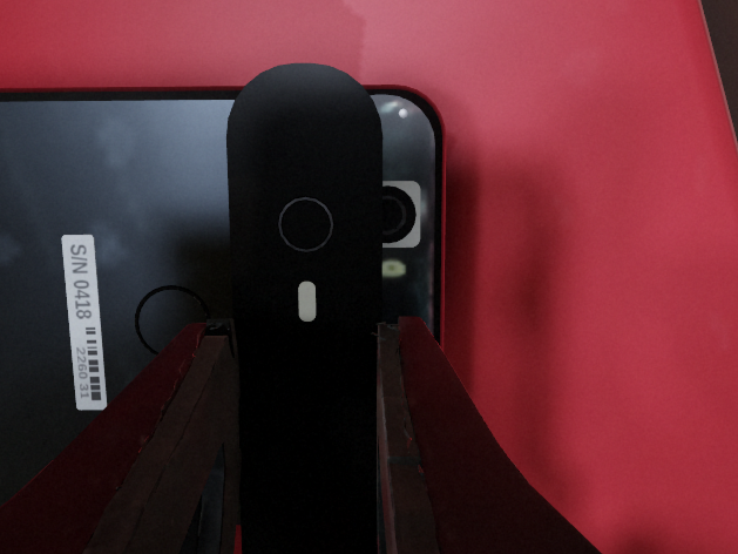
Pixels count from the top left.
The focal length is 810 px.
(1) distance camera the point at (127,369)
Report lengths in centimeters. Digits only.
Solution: 13.6
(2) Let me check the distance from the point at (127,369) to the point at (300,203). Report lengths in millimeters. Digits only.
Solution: 60
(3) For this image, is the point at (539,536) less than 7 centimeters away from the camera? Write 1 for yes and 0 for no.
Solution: 1
